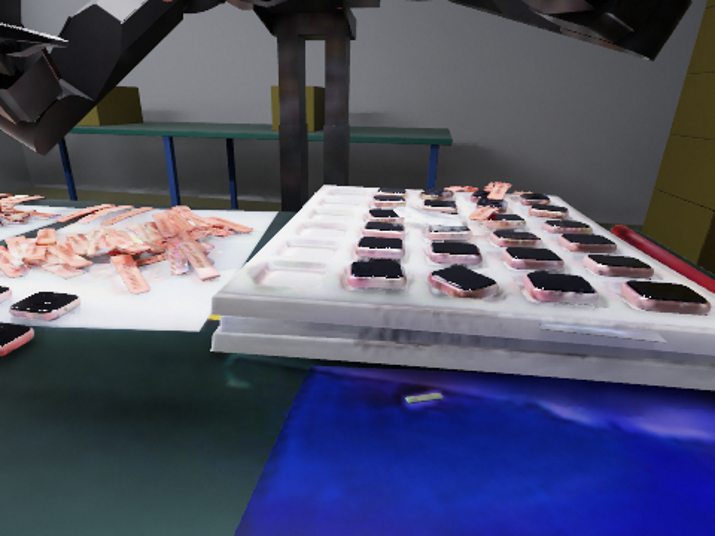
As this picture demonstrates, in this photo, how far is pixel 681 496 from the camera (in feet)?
0.663

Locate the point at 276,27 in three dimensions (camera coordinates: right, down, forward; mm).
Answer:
(-157, -460, 810)

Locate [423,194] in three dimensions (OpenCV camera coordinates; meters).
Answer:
(0.092, -0.103, 0.603)

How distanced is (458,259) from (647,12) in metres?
0.287

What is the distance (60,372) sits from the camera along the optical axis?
0.266 m

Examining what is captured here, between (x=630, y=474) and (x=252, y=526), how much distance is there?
0.179 m

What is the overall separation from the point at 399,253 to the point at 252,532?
9.60 inches

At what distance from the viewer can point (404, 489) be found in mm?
197

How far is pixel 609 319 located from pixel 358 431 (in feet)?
0.549

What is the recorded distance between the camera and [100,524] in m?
0.173

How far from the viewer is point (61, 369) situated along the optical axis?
0.269 m

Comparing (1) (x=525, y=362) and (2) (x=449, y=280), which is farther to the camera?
(2) (x=449, y=280)

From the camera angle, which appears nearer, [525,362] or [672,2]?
[525,362]

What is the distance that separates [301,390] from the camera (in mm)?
260

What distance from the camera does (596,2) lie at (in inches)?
14.08

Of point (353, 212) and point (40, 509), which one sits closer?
point (40, 509)

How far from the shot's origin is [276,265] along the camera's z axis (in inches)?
14.00
